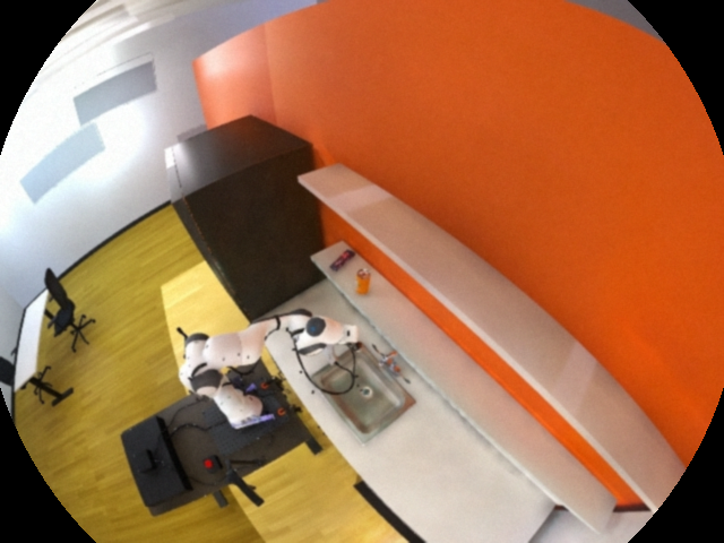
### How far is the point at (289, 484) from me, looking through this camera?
1549 mm

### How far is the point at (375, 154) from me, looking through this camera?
800 mm

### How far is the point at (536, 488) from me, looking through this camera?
852 mm

